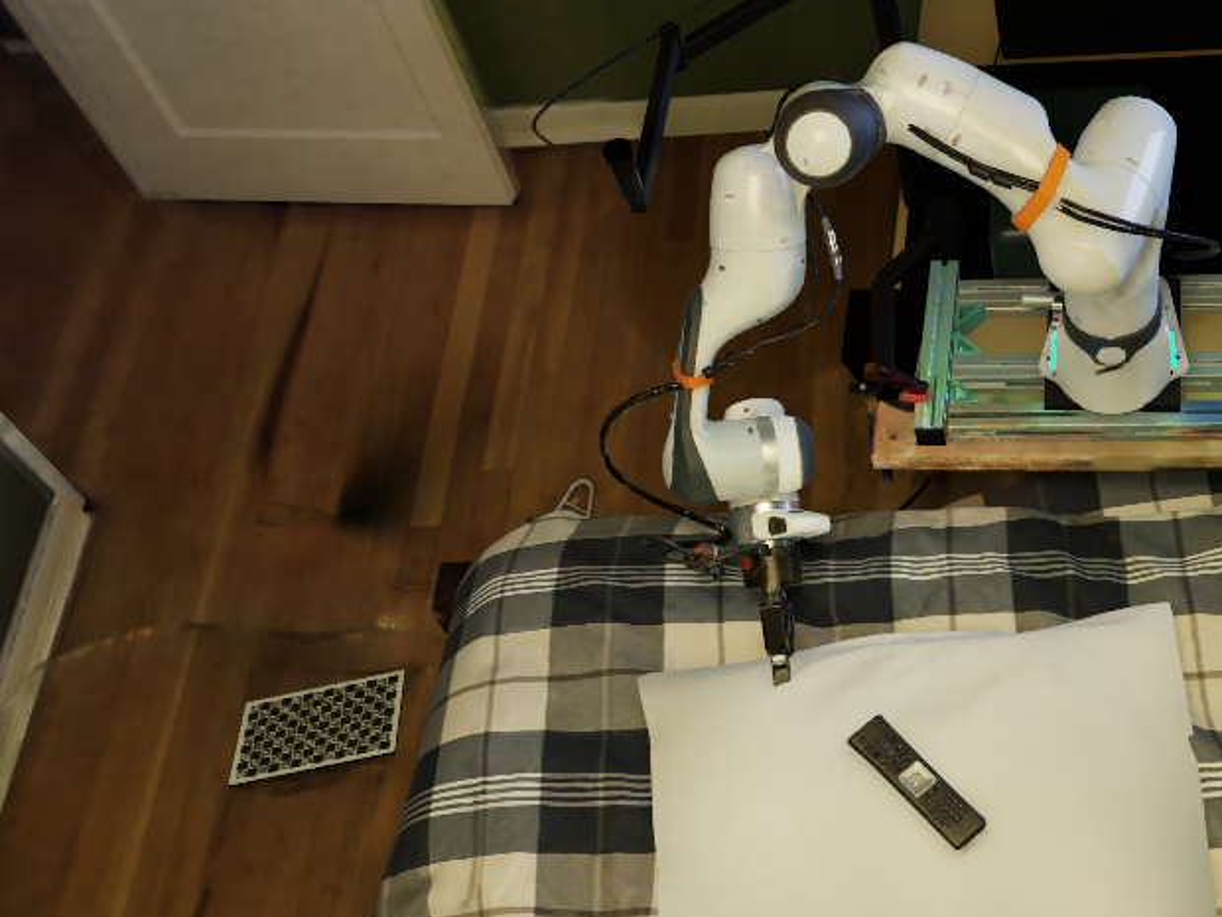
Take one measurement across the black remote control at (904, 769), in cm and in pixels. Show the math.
Real size ≈ 18.5 cm
Edge pixels: (861, 726), (973, 838)
Size in pixels = √((973 - 861)² + (838 - 726)²) = 158 px
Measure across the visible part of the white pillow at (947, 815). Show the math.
Real size ≈ 64.1 cm
Edge pixels: (656, 848), (1200, 787)
Size in pixels = √((1200 - 656)² + (848 - 787)²) = 547 px
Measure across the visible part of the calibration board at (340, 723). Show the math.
Real size ≈ 29.6 cm
Edge pixels: (236, 745), (400, 711)
Size in pixels = √((400 - 236)² + (745 - 711)²) = 167 px
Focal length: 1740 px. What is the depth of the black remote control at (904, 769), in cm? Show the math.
Distance from the camera = focal length · real size / size in pixels = 1740 · 18.5 / 158 = 203.7 cm
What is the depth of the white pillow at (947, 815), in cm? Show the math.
Distance from the camera = focal length · real size / size in pixels = 1740 · 64.1 / 547 = 203.9 cm
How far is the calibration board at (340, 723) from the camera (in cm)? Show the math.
Distance from the camera = focal length · real size / size in pixels = 1740 · 29.6 / 167 = 308.4 cm
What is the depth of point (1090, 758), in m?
2.019
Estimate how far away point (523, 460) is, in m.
3.289
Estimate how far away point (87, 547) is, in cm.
337.4
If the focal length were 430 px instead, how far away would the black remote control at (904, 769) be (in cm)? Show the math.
Distance from the camera = focal length · real size / size in pixels = 430 · 18.5 / 158 = 50.3 cm
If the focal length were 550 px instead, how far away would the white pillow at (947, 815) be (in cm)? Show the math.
Distance from the camera = focal length · real size / size in pixels = 550 · 64.1 / 547 = 64.5 cm
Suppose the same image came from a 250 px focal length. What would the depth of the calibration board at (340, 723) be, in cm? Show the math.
Distance from the camera = focal length · real size / size in pixels = 250 · 29.6 / 167 = 44.3 cm
